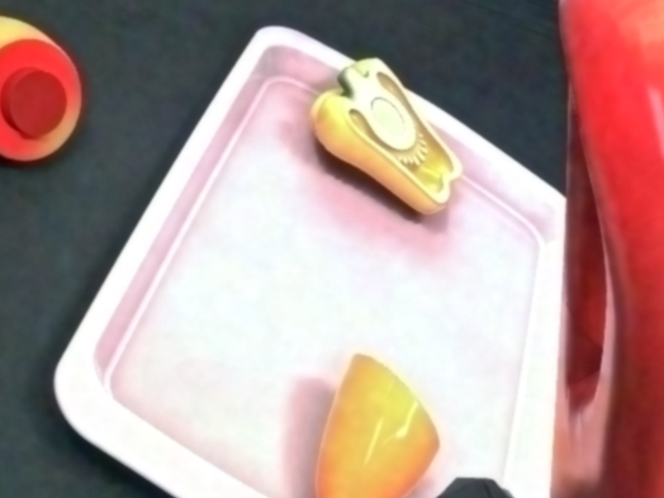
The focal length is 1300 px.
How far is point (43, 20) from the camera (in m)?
0.441
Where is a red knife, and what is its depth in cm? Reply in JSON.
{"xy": [650, 309], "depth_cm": 5.5}
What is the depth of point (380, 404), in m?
0.357
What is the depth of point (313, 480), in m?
0.366
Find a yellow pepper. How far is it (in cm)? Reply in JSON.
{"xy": [382, 115], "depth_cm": 46.5}
